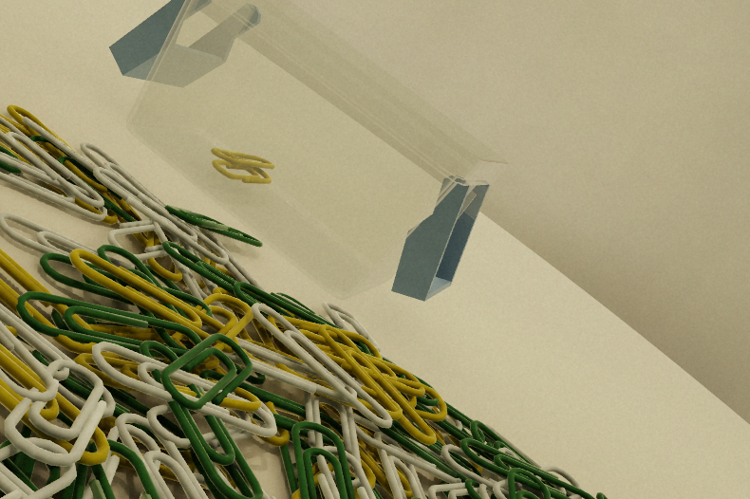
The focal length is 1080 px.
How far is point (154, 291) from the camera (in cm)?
16.0
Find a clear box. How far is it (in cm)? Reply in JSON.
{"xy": [368, 194], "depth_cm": 22.9}
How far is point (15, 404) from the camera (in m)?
0.108
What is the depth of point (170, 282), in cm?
17.7
